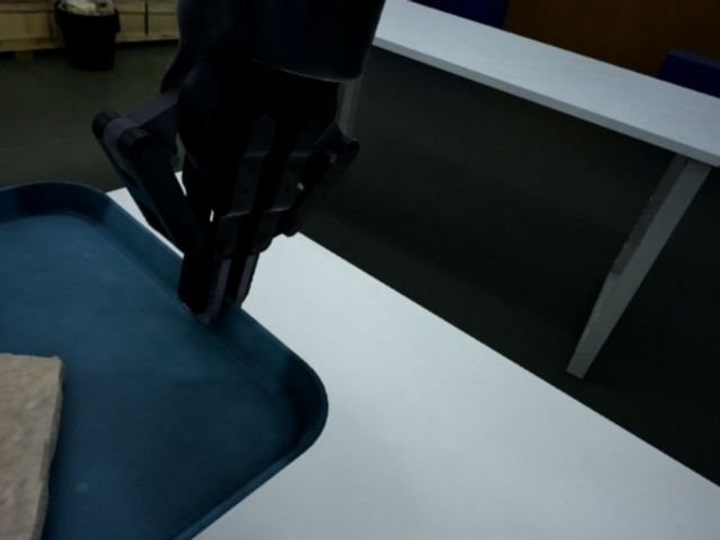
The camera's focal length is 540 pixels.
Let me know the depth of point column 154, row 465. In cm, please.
~20.4 centimetres

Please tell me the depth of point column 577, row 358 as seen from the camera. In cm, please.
~164.4 centimetres

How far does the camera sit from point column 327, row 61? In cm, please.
~19.2 centimetres

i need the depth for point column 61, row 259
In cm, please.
~28.8 centimetres

